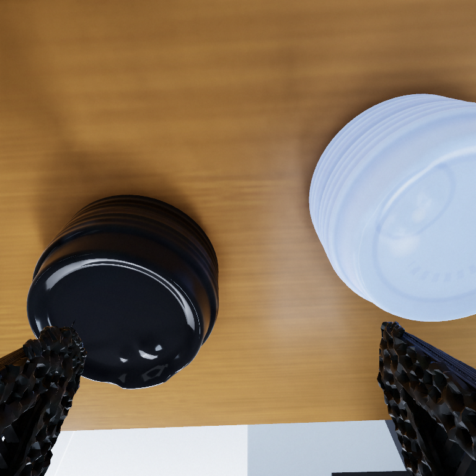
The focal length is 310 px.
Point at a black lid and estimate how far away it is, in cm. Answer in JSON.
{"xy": [129, 298], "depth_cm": 12.6}
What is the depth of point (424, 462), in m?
0.07
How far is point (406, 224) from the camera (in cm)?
10.3
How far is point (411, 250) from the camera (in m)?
0.11
